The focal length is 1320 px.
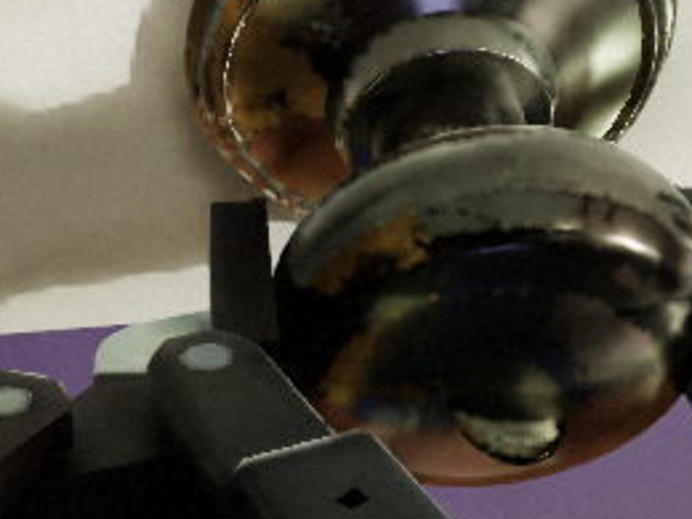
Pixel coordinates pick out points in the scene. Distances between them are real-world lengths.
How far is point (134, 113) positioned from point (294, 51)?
3.0 cm

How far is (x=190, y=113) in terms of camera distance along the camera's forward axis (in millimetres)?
189

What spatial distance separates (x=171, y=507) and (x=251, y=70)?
72 mm

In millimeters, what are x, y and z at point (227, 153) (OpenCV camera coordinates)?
(-17, -15, 187)

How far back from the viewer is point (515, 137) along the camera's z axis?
0.450 feet

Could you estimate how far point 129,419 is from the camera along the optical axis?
0.124 metres

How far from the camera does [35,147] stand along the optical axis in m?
0.191

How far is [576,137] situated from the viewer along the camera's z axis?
0.139m

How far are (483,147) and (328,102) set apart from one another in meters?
0.042

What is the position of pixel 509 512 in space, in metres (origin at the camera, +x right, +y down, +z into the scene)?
(0.061, 0.094, 0.504)

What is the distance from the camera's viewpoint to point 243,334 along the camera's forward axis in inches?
5.21

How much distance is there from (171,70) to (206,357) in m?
0.070

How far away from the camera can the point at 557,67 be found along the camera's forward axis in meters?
0.175

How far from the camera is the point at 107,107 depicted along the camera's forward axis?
18.6cm

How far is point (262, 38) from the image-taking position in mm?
171

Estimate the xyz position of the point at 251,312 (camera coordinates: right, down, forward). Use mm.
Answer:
(-10, 5, 137)
